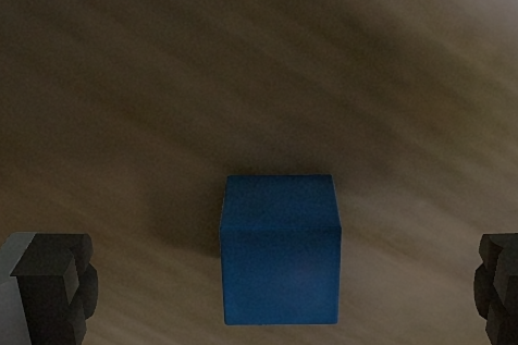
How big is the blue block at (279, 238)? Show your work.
Real span ≈ 3.5 cm
Endpoints: (279, 175), (281, 324)
Apparent span = √((281 − 279)² + (324 − 175)²) = 149 px
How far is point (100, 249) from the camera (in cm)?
17.1
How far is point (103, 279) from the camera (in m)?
0.175
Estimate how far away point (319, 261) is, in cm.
14.2
